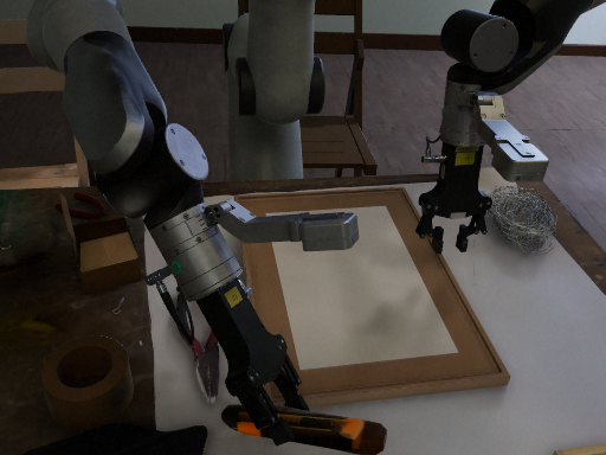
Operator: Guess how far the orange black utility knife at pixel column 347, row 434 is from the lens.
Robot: approximately 532 millimetres
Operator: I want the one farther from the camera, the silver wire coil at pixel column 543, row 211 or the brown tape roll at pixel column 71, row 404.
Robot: the silver wire coil
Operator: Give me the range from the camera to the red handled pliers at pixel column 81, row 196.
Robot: approximately 905 millimetres
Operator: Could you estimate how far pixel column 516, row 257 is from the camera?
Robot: approximately 863 millimetres
